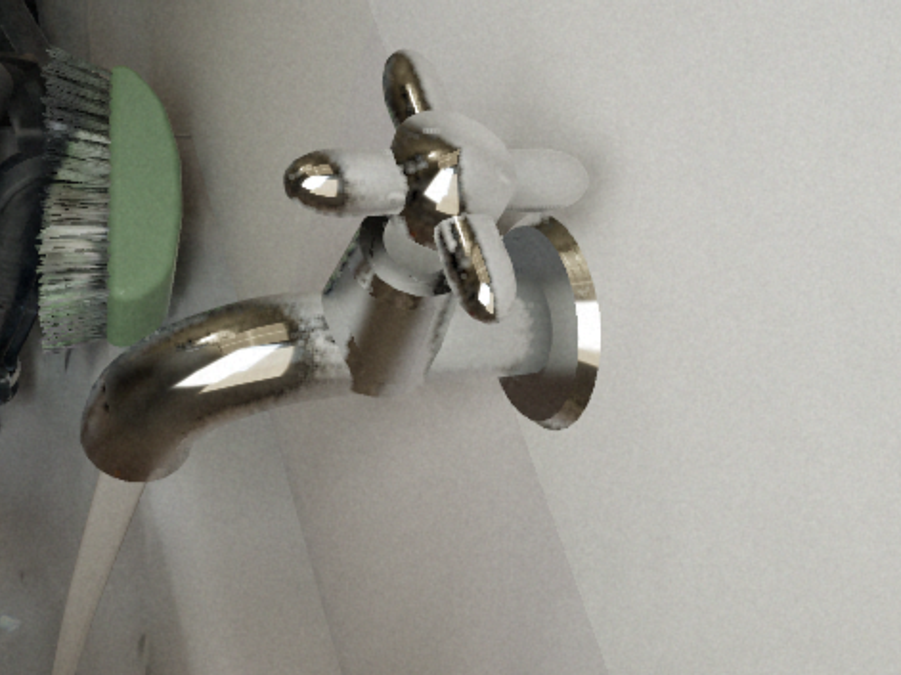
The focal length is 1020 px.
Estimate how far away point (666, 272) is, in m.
0.181
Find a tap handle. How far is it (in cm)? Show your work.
Pixel: (456, 232)
Edge pixels: (389, 254), (476, 120)
Apparent size = √((476 − 389)² + (254 − 120)²) = 160 px
Physical size ≈ 2.6 cm
Depth = focal length × physical size ÷ apparent size = 1020 × 2.6 ÷ 160 = 16.6 cm
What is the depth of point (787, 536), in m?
0.164
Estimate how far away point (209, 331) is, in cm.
18.2
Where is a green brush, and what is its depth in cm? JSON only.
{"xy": [129, 167], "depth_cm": 41.3}
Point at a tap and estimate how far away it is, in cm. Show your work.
Pixel: (400, 320)
Edge pixels: (105, 368), (598, 306)
Apparent size = √((598 − 105)² + (368 − 306)²) = 497 px
Physical size ≈ 9.2 cm
Depth = focal length × physical size ÷ apparent size = 1020 × 9.2 ÷ 497 = 18.9 cm
